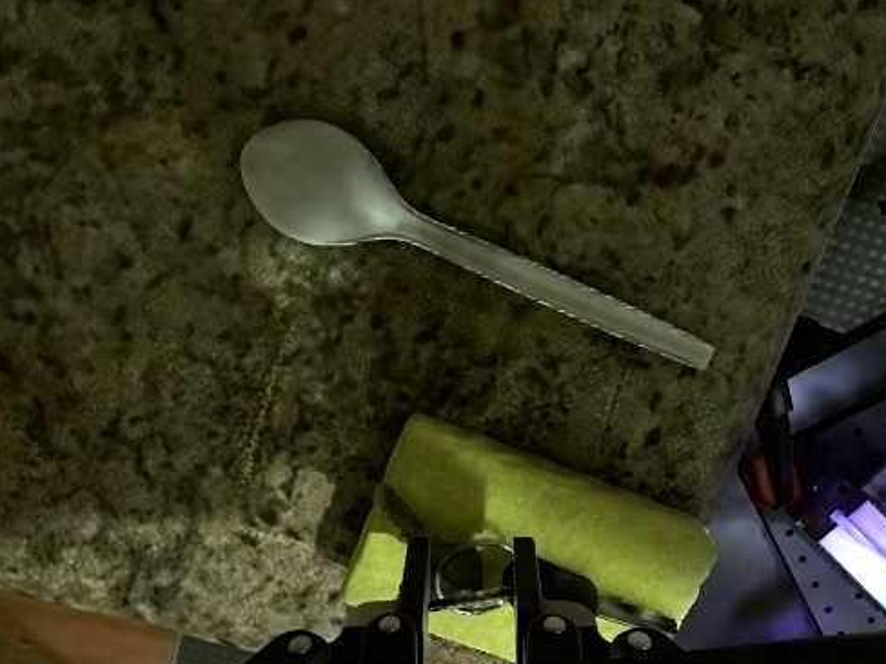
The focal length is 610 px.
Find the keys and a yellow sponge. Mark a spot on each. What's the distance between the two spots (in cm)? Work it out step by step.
Keys: pixel (445, 585), depth ≈ 20.0 cm
Yellow sponge: pixel (632, 566), depth ≈ 20.5 cm
Gap in the image plane ≈ 6.3 cm
Depth gap = 20.5 - 20.0 = 0.5 cm
Total distance = √(gap in the image plane² + depth gap²) = √(6.3² + 0.5²) = 6.3 cm
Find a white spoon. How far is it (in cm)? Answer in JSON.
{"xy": [324, 185], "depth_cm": 18.5}
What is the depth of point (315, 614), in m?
0.233
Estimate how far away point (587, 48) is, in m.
0.189
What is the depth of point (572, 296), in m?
0.204
